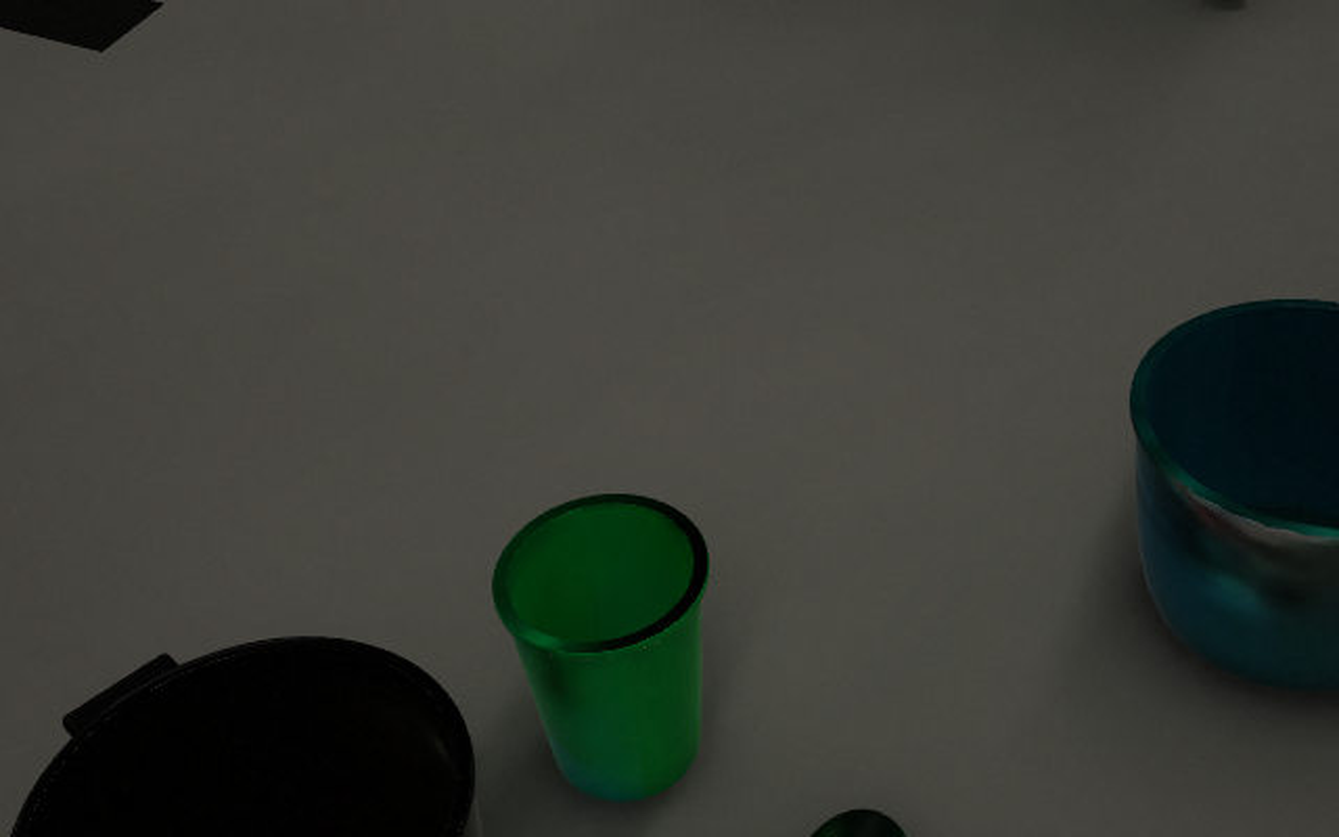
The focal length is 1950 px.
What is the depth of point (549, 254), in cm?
79.4
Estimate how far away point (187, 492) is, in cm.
70.2
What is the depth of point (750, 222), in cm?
80.0
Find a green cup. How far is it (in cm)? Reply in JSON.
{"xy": [607, 727], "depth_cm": 55.2}
